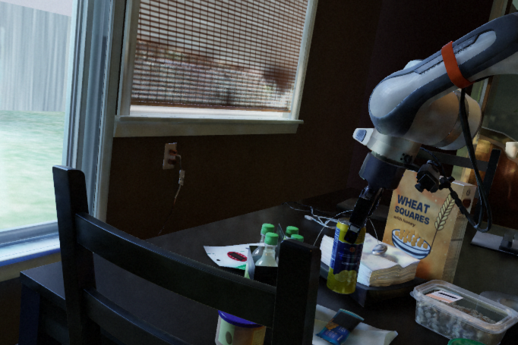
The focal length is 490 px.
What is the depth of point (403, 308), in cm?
108.7
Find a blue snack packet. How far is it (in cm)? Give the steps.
Position in the image: (335, 332)
Opposite edges: (331, 319), (349, 336)
Span in pixels = √((349 − 331)² + (336 − 319)²) = 25 px
Actual span ≈ 4.9 cm
Distance from the camera = focal length × actual span / span in pixels = 490 × 4.9 / 25 = 96.0 cm
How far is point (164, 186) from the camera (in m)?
2.12
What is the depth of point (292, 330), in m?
0.52
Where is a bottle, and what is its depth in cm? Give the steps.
Position in the image: (269, 258)
Opposite edges: (266, 266), (267, 244)
Span in pixels = √((267 − 266)² + (266 − 244)²) = 22 px
Actual span ≈ 4.3 cm
Distance from the camera = focal length × actual span / span in pixels = 490 × 4.3 / 22 = 95.8 cm
